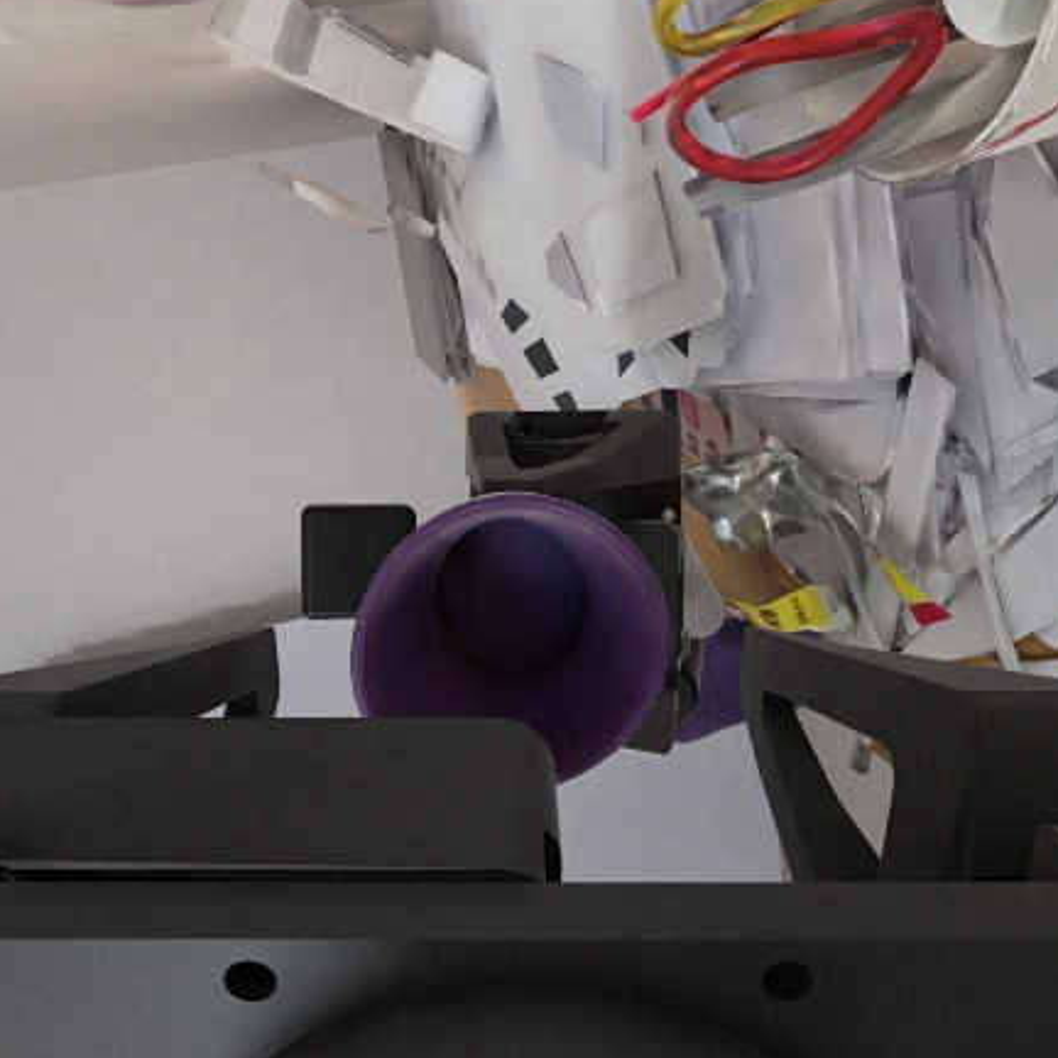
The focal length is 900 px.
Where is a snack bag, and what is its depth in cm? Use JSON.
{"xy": [733, 500], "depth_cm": 54.5}
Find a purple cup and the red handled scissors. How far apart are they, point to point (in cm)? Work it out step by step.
Purple cup: pixel (498, 589), depth: about 24.4 cm
Red handled scissors: pixel (846, 45), depth: about 30.4 cm
Offset in the image plane: about 21.4 cm
Depth offset = 30.4 - 24.4 = 6.0 cm
Straight-line distance = sqrt(offset in the image plane^2 + depth offset^2) = sqrt(21.4^2 + 6.0^2) = 22.2 cm
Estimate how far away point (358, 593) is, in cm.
32.8
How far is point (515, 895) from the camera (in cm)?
7.0
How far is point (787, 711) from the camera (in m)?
0.158
